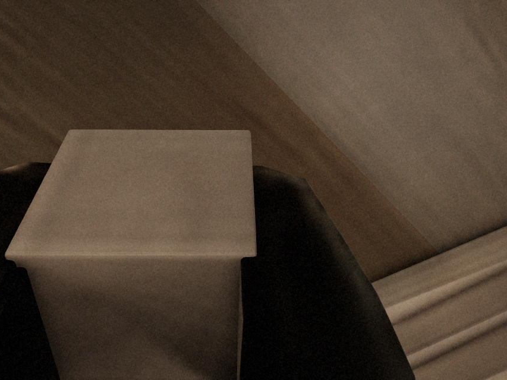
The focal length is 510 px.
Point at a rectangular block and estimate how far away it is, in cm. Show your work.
Pixel: (435, 323)
Endpoints: (458, 294), (479, 337)
Span in the image = sqrt((479 - 458)**2 + (337 - 294)**2) = 48 px
Actual span ~ 1.5 cm
Distance = focal length * actual span / span in the image = 510 * 1.5 / 48 = 15.9 cm
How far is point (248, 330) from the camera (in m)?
0.049
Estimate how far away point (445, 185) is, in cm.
16.7
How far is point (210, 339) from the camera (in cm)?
6.6
